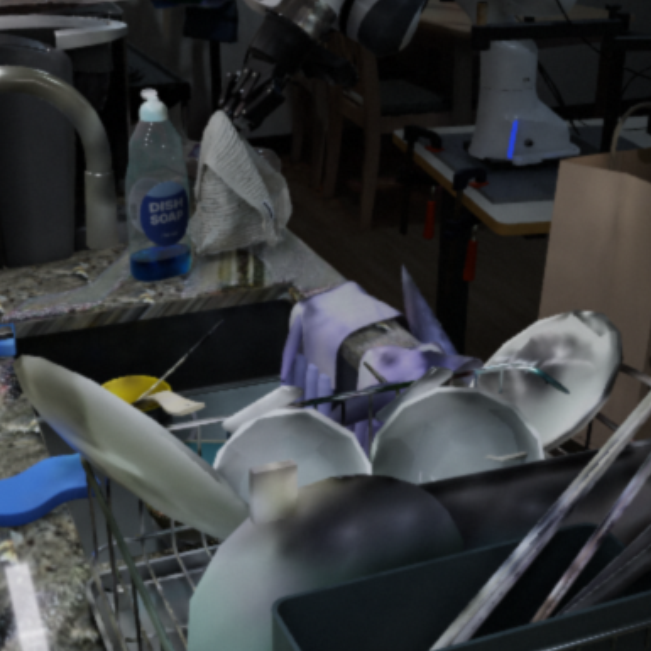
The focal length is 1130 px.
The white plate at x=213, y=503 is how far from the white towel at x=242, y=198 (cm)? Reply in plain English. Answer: Somewhere around 89.7cm.
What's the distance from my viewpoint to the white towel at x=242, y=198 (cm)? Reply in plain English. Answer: It's roughly 153.0cm from the lens.
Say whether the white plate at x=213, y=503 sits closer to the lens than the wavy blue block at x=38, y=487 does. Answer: yes
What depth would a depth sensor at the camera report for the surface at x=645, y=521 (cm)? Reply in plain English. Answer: It's about 77.1cm away.
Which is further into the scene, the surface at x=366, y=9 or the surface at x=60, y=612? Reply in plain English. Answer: The surface at x=366, y=9 sits farther back.
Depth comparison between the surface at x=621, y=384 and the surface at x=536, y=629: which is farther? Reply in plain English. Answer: The surface at x=621, y=384 sits farther back.
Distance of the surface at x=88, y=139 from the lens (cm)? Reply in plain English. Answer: 104.2cm from the camera.
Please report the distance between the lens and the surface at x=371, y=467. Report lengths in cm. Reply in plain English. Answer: Its depth is about 82.0cm.
